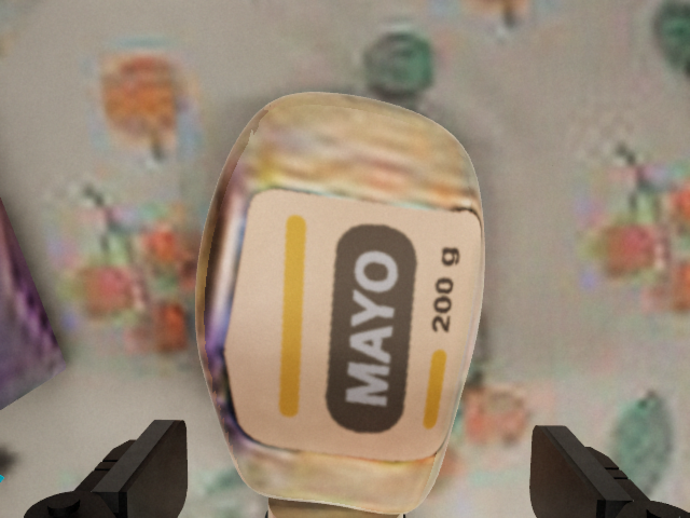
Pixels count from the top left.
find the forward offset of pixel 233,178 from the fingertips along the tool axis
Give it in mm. 11 mm ahead.
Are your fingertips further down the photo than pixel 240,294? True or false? True.
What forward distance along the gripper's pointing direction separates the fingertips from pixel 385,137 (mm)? About 8 mm along the axis.
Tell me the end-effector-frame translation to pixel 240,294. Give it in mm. It's 30 mm to the left, 39 mm up and 5 mm forward in the gripper's frame.
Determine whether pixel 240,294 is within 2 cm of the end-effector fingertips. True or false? False.
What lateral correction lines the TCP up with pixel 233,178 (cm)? My estimate is 3.3 cm to the left.
